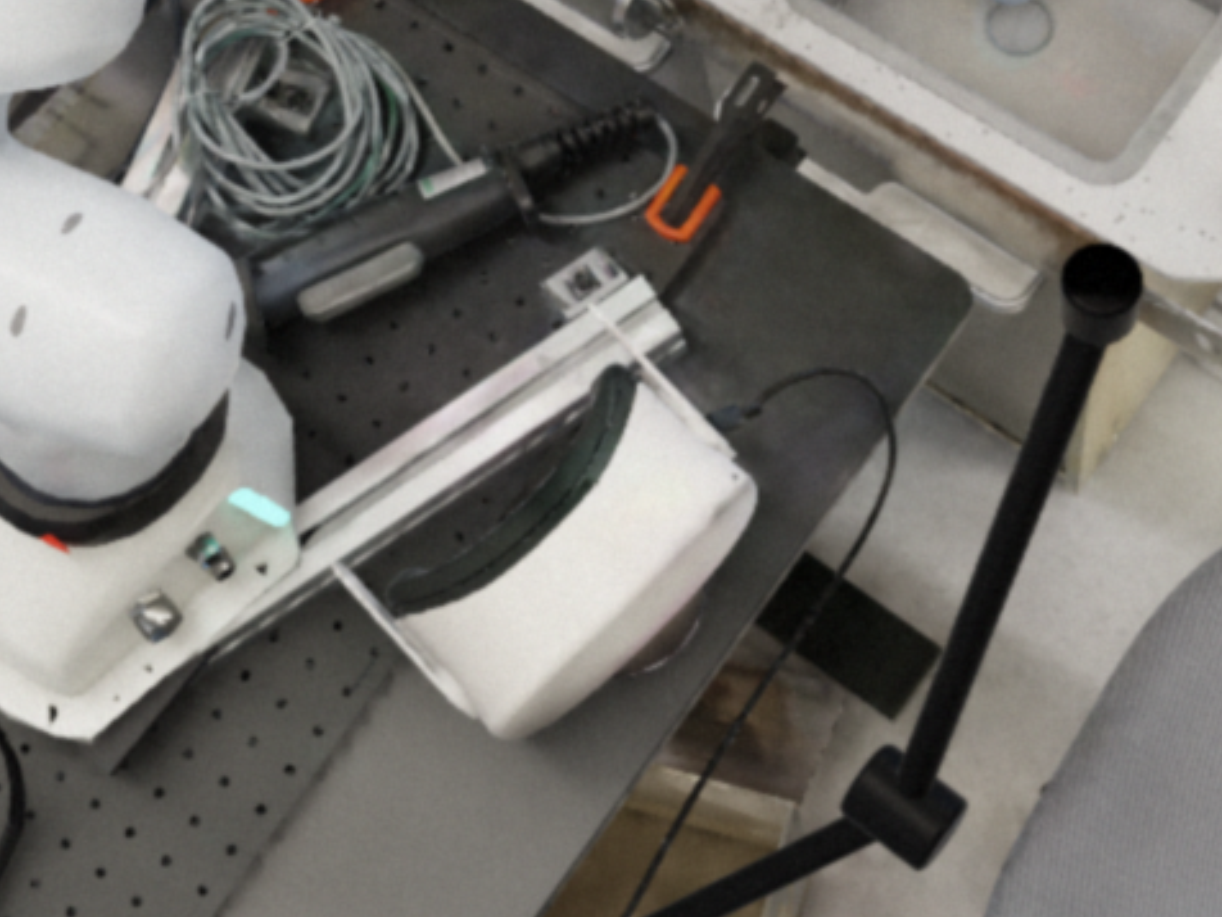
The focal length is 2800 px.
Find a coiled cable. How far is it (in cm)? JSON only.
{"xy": [329, 34], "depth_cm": 157.9}
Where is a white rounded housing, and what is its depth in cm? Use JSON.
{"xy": [584, 594], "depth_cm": 132.2}
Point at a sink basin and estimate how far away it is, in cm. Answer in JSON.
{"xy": [1025, 78], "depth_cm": 177.2}
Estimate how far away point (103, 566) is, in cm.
139.5
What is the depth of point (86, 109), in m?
1.652
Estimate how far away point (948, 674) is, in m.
1.139
